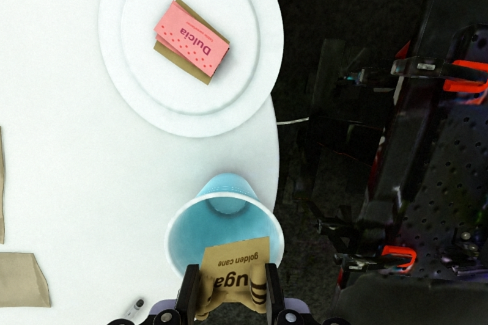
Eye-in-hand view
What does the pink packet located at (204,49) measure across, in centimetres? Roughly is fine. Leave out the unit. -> 3
